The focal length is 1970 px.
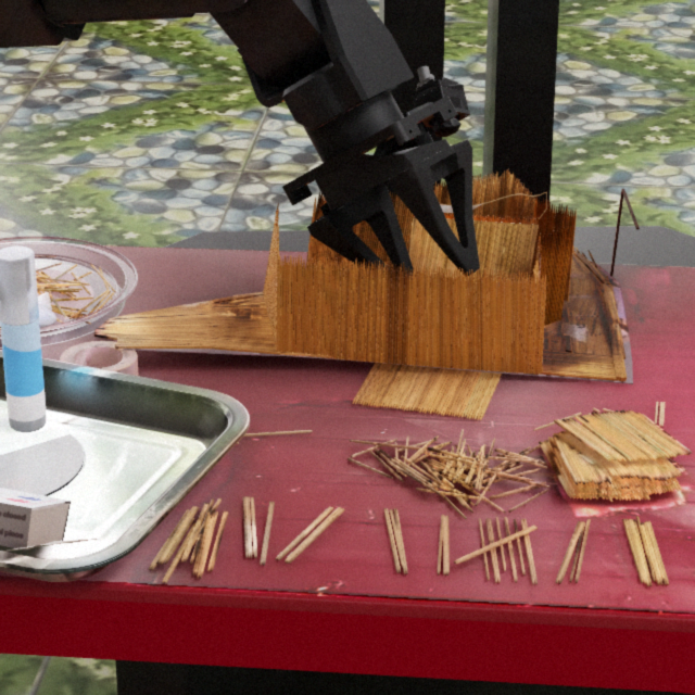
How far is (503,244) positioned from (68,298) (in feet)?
0.933

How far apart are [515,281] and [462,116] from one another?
15.7cm

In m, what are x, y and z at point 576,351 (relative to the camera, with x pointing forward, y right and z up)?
(1.217, 0.141, -0.002)

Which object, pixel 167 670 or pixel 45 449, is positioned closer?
pixel 45 449

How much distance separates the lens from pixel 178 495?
1019mm

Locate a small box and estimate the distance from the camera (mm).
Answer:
[21, 512], 974 mm

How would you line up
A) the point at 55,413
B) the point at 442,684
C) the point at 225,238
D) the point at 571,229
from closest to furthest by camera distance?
1. the point at 55,413
2. the point at 571,229
3. the point at 442,684
4. the point at 225,238

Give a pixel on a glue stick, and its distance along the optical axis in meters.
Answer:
[23, 352], 1.100 meters

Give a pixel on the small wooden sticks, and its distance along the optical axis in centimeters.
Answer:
(178, 536), 101.7 centimeters

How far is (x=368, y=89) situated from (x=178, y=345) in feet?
0.633

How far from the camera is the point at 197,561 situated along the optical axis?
1.000m

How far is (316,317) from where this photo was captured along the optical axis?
1.183 meters

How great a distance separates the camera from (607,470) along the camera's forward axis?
3.507 ft

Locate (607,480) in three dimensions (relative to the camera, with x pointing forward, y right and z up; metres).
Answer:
(1.051, 0.139, -0.071)

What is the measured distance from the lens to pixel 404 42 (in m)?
1.628

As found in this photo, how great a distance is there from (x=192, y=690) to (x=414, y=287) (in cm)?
54.6

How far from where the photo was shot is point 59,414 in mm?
1144

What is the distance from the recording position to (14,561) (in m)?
0.961

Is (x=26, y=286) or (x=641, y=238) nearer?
(x=26, y=286)

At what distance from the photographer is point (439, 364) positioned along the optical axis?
46.81 inches
